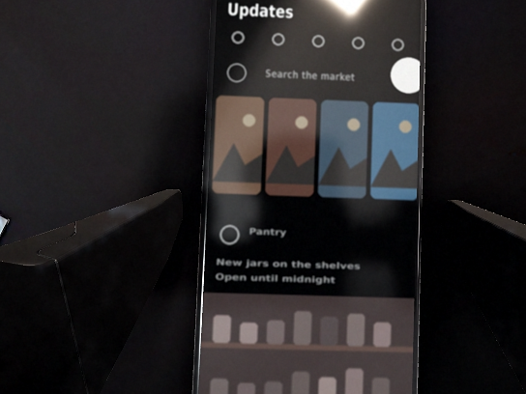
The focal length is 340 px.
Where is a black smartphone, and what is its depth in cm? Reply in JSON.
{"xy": [353, 157], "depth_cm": 11.4}
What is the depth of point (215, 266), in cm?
11.1
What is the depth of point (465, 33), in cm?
12.6
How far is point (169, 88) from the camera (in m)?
0.122
